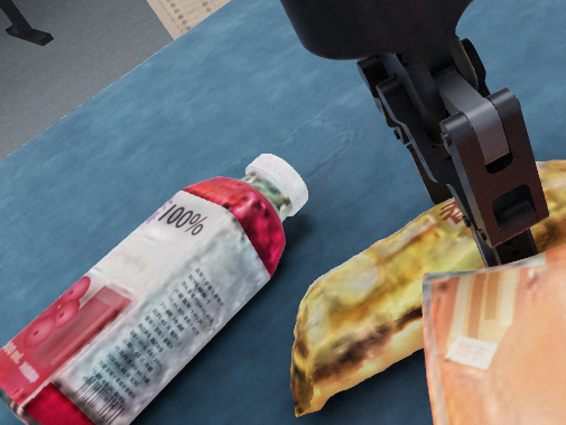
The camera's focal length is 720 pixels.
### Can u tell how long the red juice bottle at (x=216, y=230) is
17.1 centimeters

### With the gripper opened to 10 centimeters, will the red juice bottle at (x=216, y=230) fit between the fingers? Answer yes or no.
yes

